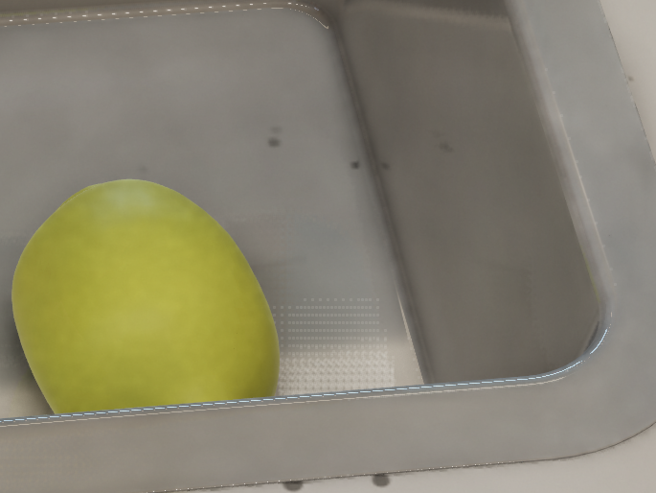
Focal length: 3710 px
distance camera the surface at x=63, y=221
[m] Answer: 0.573
How far is the surface at x=163, y=193 from where the picture was taken? [m] Answer: 0.575
Compared with the surface at x=88, y=45, is the surface at x=15, y=492 closer to the camera? Answer: yes
